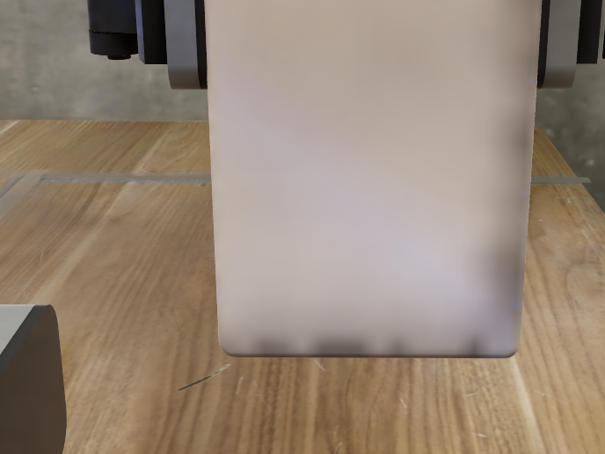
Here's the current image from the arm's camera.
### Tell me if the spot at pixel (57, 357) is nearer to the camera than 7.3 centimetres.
no

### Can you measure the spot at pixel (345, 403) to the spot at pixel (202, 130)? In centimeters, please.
roughly 60.1 centimetres

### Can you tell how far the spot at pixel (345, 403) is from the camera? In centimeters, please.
roughly 50.7 centimetres

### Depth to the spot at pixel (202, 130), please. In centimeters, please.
roughly 106.5 centimetres

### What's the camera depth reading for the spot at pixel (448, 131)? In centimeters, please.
roughly 17.4 centimetres

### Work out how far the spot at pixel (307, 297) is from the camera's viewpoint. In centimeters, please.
roughly 18.5 centimetres

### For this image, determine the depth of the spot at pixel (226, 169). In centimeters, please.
roughly 17.8 centimetres

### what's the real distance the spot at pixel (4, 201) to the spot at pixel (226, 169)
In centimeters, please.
roughly 69.1 centimetres

